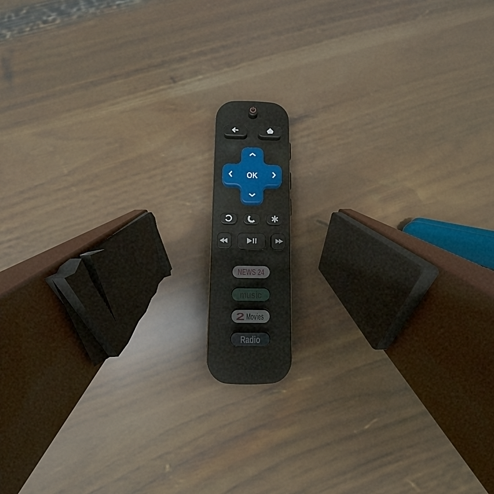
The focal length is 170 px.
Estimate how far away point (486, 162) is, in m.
0.110
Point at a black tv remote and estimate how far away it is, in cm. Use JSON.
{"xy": [248, 262], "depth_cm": 8.1}
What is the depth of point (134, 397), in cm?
9.0
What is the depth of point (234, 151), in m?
0.087
